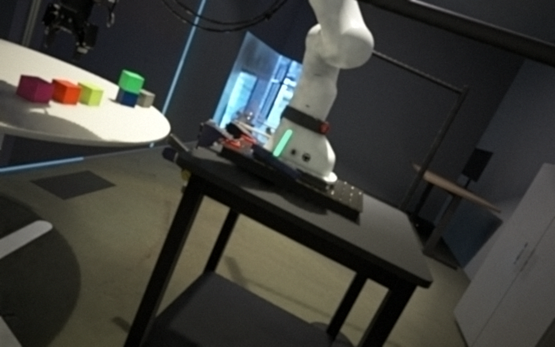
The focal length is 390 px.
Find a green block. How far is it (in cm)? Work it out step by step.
Pixel: (126, 78)
Edge pixels: (120, 78), (141, 86)
Size in pixels = sqrt((141 - 120)^2 + (86 - 78)^2) = 22 px
Actual size: about 7.2 cm
Depth = focal length * actual size / size in pixels = 390 * 7.2 / 22 = 127.6 cm
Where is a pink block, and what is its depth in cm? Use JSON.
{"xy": [43, 89], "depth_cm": 93.6}
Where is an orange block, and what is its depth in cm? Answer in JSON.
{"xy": [63, 94], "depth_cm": 100.9}
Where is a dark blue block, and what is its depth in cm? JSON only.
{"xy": [126, 98], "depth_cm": 128.5}
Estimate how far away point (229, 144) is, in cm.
102.9
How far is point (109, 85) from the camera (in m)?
1.51
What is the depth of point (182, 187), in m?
1.07
